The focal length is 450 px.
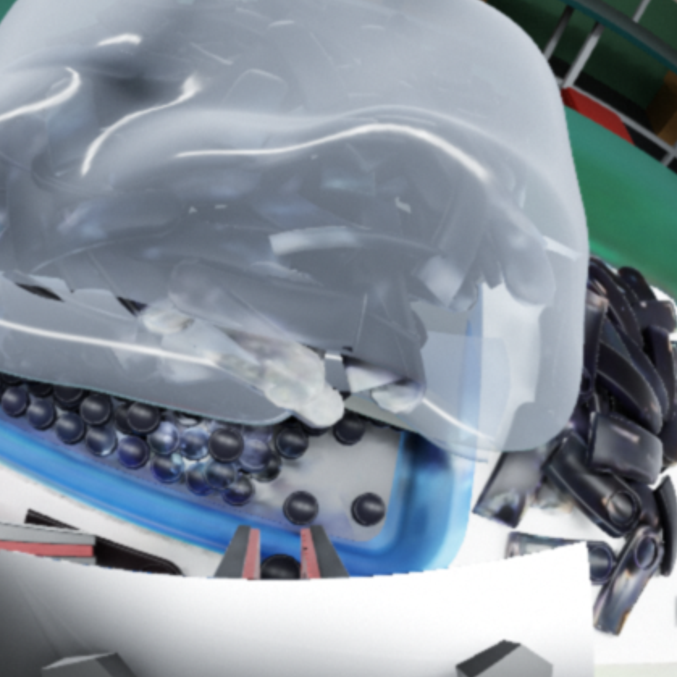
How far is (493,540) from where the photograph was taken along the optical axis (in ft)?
0.722

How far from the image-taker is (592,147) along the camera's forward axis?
0.480 m

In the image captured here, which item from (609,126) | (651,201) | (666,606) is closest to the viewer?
(666,606)

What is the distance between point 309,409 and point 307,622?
0.547 feet

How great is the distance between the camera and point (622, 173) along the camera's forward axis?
0.473 m

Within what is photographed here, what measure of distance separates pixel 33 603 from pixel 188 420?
0.659ft

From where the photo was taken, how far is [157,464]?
0.624 ft

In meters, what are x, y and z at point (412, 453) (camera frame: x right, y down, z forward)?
(0.040, 0.060, 0.229)

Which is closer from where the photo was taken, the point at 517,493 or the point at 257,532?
the point at 257,532

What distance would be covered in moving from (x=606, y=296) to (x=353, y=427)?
0.214 metres

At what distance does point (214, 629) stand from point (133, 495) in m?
0.188

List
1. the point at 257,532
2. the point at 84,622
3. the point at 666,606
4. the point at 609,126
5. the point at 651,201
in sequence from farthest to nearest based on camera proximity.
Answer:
1. the point at 609,126
2. the point at 651,201
3. the point at 666,606
4. the point at 257,532
5. the point at 84,622

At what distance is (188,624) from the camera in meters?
0.015

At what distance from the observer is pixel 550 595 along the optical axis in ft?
0.055

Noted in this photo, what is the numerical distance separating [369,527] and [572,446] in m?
0.125

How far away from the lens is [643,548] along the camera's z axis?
22.4cm

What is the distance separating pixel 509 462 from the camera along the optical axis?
0.751 ft

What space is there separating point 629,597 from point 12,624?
0.323m

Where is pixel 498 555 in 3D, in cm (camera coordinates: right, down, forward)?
(9.0, 11.7, 21.7)

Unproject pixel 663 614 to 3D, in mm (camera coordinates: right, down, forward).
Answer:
(234, 191, 218)

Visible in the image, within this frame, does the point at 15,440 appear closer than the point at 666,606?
Yes

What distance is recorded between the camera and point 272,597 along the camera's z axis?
0.052 feet

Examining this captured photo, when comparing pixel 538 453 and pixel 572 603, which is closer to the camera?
pixel 572 603
